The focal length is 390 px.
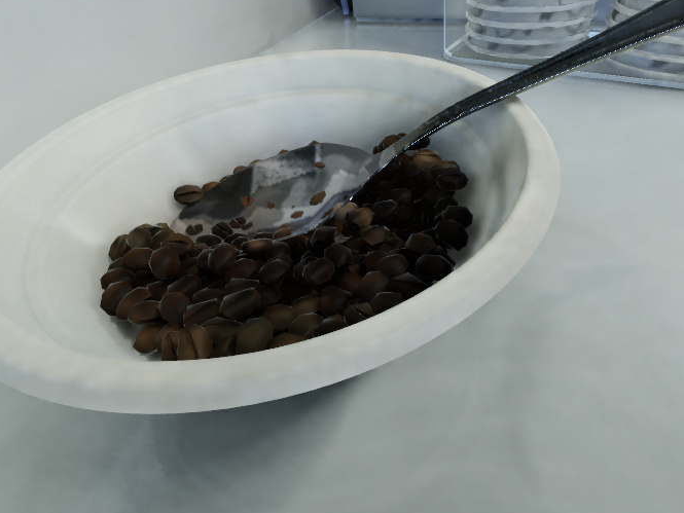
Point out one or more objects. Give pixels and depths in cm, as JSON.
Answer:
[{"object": "coffee beans", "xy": [143, 239], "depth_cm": 12.8}, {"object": "metal spoon", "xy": [284, 186], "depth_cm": 15.4}]

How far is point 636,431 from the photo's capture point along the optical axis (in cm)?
9.6

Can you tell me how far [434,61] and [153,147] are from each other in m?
0.111

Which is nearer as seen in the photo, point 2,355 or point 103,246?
point 2,355

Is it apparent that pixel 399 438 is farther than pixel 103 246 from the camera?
No

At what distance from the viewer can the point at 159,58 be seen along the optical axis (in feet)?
0.852

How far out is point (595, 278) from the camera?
0.426ft

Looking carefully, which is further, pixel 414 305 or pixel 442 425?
pixel 442 425

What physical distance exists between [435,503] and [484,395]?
0.030m

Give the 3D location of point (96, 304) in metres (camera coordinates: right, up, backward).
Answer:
(-0.068, -0.013, -0.112)

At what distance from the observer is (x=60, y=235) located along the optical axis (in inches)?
4.62

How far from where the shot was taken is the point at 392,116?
0.510 feet

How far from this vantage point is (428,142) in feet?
0.461

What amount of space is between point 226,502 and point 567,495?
79 millimetres

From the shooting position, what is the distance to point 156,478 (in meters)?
0.104

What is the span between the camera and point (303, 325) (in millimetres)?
96

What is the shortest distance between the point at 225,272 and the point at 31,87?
17.4 centimetres

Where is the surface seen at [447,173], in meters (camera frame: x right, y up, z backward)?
(0.034, 0.027, -0.124)
